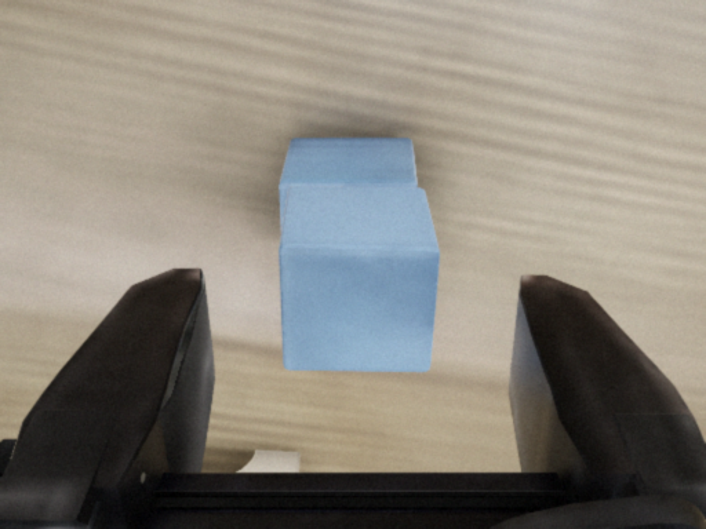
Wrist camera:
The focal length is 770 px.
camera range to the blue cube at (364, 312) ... 15 cm.
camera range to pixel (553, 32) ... 17 cm.
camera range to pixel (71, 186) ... 19 cm.
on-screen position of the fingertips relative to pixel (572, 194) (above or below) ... Below.
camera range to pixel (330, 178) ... 16 cm.
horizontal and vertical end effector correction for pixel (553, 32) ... Right: 4 cm / up: 3 cm.
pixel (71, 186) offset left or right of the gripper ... Left: 7 cm.
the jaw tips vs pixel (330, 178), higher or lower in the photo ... Lower.
